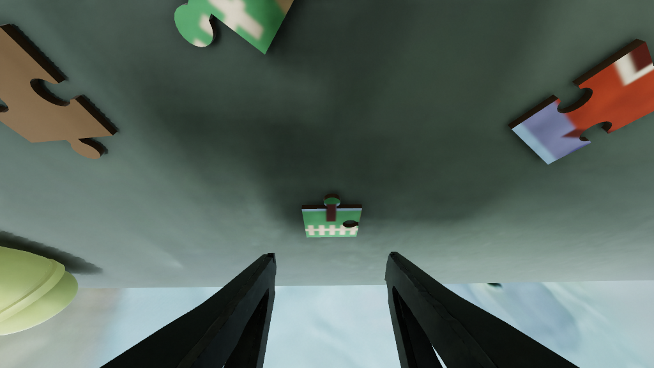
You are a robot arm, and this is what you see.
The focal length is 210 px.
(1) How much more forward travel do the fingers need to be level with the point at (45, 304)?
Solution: 2.3cm
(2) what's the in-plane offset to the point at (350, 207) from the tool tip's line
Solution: 1.0cm right, 1.7cm up
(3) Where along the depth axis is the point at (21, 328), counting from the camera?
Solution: 13.7cm
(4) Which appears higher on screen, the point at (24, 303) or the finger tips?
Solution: the finger tips
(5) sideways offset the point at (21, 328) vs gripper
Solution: 19.8cm left
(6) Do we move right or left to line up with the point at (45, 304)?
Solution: left
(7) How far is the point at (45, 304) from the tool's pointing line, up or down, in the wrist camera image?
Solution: 5.9cm down
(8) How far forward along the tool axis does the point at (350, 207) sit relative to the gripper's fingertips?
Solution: 2.0cm
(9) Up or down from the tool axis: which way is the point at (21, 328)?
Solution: down
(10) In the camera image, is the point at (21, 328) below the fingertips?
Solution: yes
